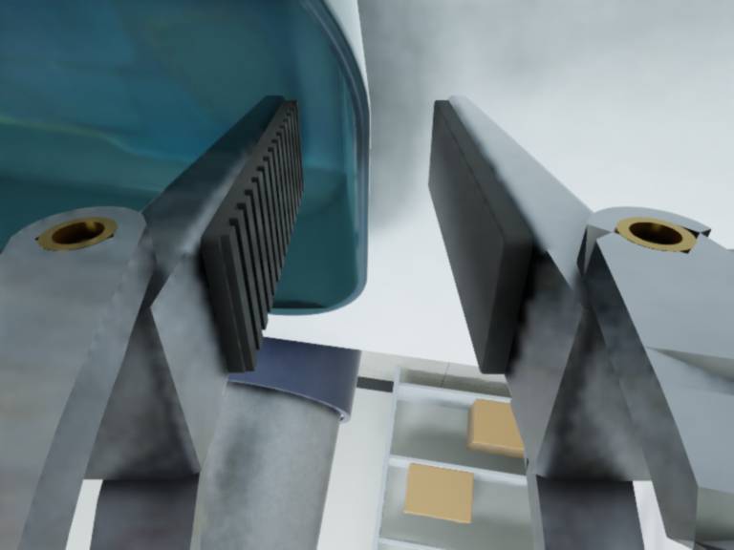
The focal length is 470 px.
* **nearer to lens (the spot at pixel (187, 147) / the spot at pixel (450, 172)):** The spot at pixel (450, 172).
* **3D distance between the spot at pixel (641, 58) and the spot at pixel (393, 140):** 82 mm.
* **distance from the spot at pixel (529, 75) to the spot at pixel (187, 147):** 135 mm.
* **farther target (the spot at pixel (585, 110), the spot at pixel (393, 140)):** The spot at pixel (393, 140).
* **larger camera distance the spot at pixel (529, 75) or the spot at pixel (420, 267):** The spot at pixel (420, 267).
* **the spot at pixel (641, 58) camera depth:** 135 mm.
